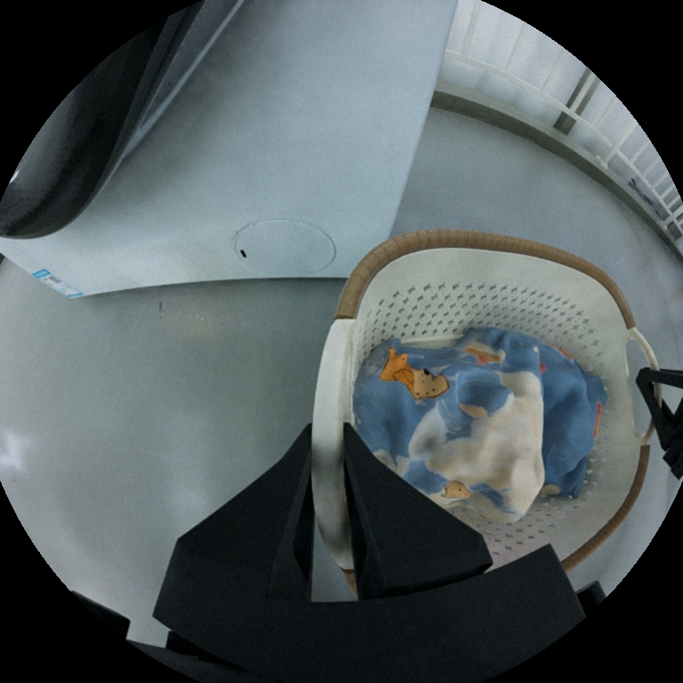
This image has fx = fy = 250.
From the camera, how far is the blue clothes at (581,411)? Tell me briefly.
5.5 in or so.
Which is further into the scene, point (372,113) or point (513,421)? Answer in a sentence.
Point (513,421) is farther.
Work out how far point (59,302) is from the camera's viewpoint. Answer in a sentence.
Its depth is about 12.8 in.
